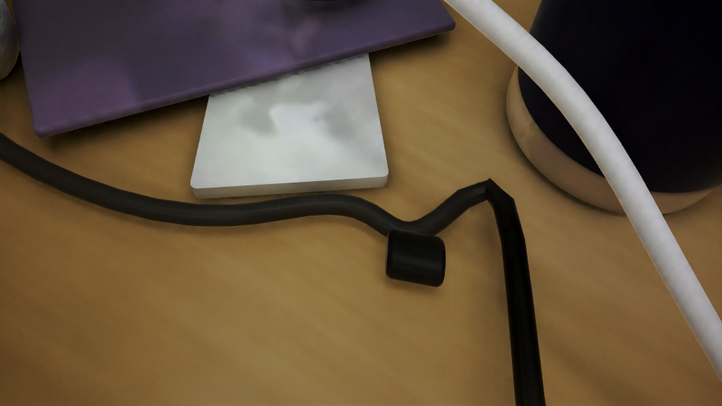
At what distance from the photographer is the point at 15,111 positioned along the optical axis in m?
0.17

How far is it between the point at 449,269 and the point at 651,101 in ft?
0.22

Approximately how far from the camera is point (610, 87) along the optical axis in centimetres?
13.1

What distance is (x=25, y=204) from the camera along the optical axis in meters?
0.16

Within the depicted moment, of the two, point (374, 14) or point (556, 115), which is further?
point (374, 14)

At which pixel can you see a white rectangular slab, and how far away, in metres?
(267, 130), 0.168 metres

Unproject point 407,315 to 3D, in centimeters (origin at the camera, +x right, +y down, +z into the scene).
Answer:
(1.3, 3.1, 14.9)

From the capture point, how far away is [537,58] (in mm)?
94

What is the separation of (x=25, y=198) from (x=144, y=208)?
0.04 m

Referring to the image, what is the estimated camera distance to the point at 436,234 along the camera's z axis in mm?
155

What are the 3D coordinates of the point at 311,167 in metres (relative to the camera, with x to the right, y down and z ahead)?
(-0.015, -0.011, 0.162)

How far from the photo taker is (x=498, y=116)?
0.18 m

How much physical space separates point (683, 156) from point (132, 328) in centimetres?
15.0

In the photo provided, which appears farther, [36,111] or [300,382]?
[36,111]

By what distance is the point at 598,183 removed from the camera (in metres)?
0.16

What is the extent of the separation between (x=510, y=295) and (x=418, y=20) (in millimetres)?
107

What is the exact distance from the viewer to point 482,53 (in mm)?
199

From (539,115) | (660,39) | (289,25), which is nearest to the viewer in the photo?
(660,39)
